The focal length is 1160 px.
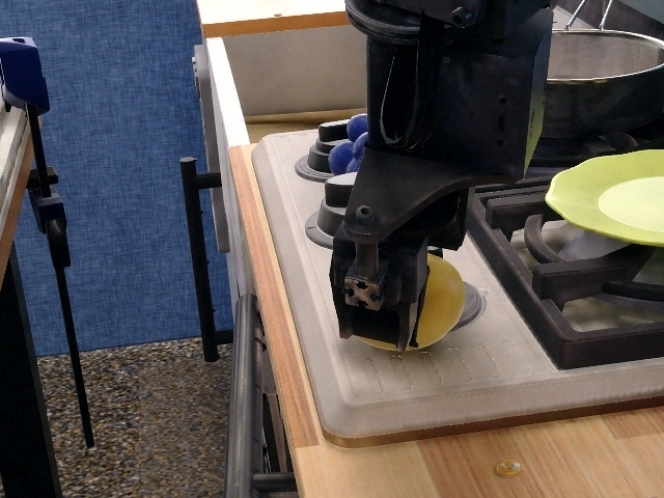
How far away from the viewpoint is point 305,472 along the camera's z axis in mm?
349

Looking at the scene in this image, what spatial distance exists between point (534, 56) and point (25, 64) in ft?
1.323

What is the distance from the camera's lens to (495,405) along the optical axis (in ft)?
1.185

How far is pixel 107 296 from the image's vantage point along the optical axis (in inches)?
58.05

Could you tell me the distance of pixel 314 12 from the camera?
3.106 ft

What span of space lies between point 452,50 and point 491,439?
0.125 m

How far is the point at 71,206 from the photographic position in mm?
1422

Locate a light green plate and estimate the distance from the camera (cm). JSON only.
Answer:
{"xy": [619, 202], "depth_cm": 43.1}

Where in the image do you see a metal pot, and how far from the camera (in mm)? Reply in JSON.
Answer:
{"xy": [599, 65], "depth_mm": 585}

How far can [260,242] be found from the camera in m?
0.514

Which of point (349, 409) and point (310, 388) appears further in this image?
point (310, 388)

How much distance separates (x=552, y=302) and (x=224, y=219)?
0.757 meters

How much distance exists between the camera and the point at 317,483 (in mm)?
343

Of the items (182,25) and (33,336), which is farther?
(33,336)

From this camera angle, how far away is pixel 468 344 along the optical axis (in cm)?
39.0

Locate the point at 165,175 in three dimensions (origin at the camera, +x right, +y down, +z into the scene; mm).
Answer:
(-204, -90, 1424)

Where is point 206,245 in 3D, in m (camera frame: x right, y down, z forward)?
(-0.158, -0.005, 1.468)

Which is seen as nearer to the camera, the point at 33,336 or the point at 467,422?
the point at 467,422

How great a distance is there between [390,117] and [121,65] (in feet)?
3.622
